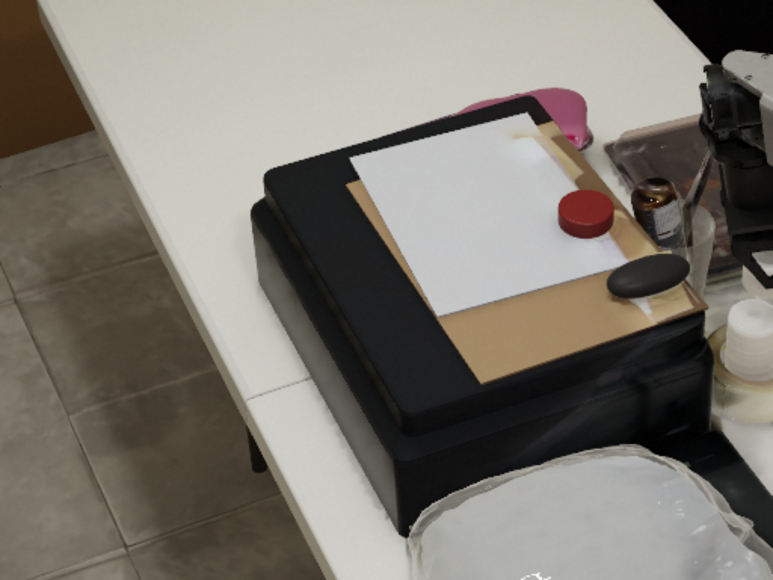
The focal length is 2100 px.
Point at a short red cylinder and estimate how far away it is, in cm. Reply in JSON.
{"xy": [586, 213], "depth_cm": 216.6}
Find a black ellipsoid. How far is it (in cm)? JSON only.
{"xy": [630, 280], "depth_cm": 208.4}
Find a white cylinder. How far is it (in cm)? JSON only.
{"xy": [757, 330], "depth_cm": 213.5}
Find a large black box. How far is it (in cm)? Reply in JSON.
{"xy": [351, 304], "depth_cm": 212.1}
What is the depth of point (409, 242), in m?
2.18
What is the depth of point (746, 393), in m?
2.15
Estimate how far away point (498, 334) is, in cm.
207.1
